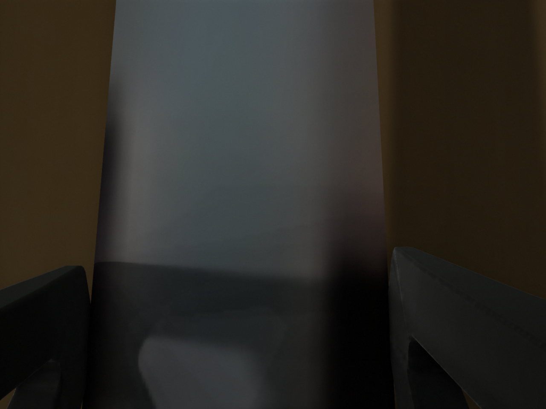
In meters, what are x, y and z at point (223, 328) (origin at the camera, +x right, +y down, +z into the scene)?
(-0.007, 0.019, 0.092)

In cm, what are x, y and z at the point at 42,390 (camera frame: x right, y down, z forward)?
(-3.0, 2.5, 8.0)

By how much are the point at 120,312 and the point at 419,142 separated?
0.119 meters

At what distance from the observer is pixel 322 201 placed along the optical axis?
0.313 ft

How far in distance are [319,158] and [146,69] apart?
0.105ft

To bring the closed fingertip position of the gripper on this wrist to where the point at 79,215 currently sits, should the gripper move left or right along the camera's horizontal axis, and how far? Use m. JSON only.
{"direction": "left", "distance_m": 0.052}

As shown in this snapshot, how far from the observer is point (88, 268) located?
0.177 meters

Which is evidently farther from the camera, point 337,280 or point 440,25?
point 440,25

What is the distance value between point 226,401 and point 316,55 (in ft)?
0.185

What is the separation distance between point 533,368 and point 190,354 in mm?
57

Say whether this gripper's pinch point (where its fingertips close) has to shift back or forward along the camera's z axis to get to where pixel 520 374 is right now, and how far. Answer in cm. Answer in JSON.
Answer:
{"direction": "back", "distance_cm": 4.6}

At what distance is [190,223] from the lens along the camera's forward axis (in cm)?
9.5

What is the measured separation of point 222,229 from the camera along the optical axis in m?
0.095

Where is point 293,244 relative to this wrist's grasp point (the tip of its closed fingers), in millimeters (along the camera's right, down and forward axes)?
(8, -7, 1)

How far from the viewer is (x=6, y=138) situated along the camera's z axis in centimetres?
18.5

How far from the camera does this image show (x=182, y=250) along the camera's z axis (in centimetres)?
9.4

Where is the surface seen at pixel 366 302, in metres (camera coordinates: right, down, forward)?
(0.014, 0.015, 0.092)

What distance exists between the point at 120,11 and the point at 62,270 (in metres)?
0.045

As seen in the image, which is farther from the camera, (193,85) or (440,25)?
(440,25)

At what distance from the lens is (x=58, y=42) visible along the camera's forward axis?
0.629ft

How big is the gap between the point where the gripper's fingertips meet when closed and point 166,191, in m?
0.020

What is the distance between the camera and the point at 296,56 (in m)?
0.100

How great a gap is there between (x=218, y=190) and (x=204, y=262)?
0.012 m

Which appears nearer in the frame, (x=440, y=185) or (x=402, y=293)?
(x=402, y=293)

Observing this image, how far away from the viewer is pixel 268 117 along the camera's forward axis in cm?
9.8
